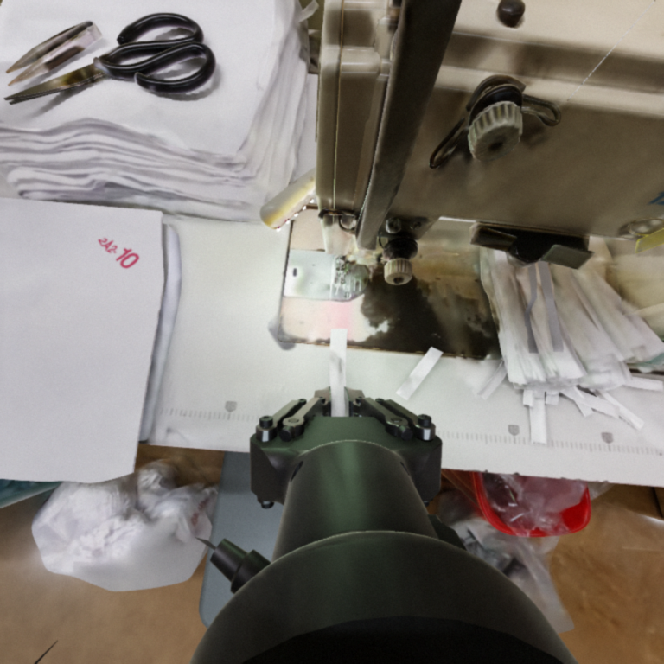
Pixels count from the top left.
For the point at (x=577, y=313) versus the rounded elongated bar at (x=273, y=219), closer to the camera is the rounded elongated bar at (x=273, y=219).
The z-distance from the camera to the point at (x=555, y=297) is 9.7 inches.
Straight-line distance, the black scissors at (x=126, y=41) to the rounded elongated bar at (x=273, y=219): 12.4 inches.
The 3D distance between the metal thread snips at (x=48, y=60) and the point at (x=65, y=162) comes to 4.3 inches.
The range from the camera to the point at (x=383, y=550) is 1.4 inches.
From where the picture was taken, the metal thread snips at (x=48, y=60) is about 10.4 inches away.
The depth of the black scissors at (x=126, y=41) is 10.4 inches.
